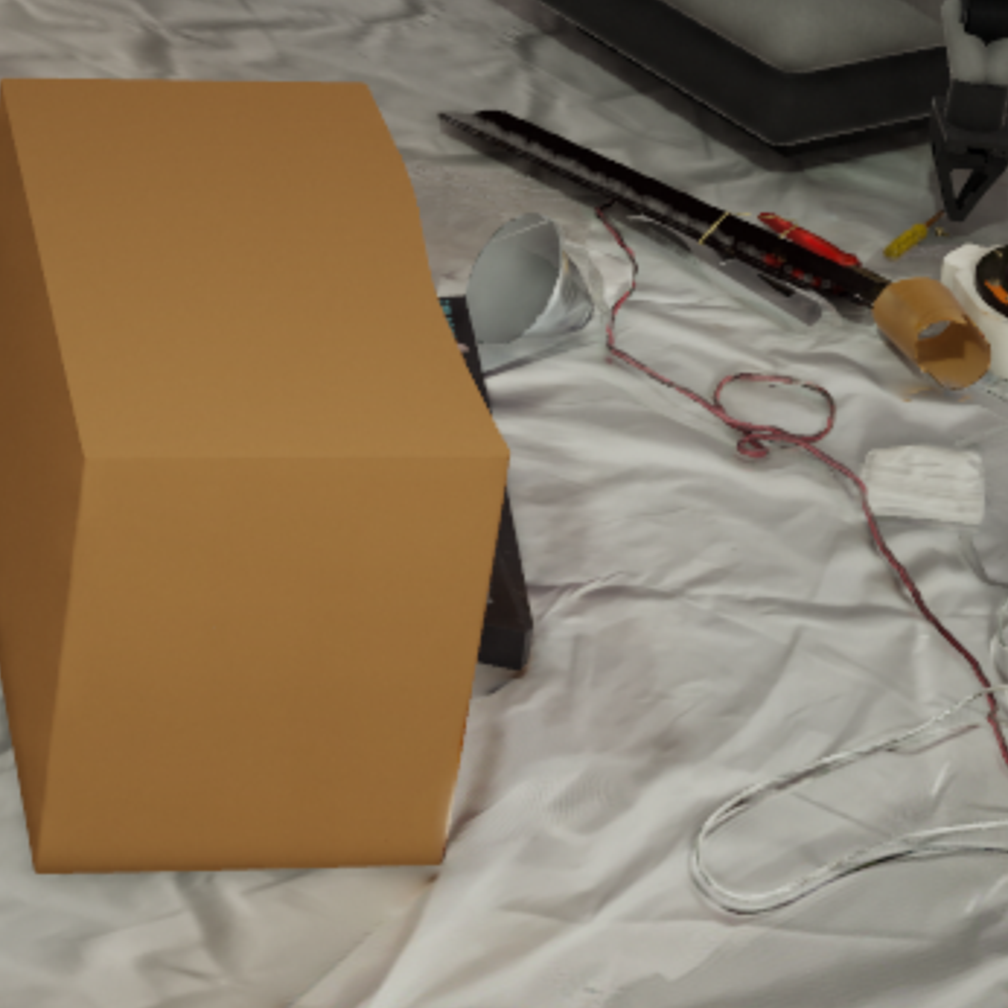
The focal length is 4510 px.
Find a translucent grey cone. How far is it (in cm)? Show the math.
Location: (511, 281)
Endpoints: (519, 216), (545, 337)
Size in the image = √((545 − 519)² + (337 − 216)²) = 124 px
True size ≈ 11.7 cm
Distance from the camera = focal length × true size / size in the image = 4510 × 11.7 / 124 = 425.5 cm
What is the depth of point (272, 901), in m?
3.209
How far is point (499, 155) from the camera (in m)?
4.390
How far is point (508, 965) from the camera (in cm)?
317.0
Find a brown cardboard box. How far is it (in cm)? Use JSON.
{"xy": [257, 444], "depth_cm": 310.7}
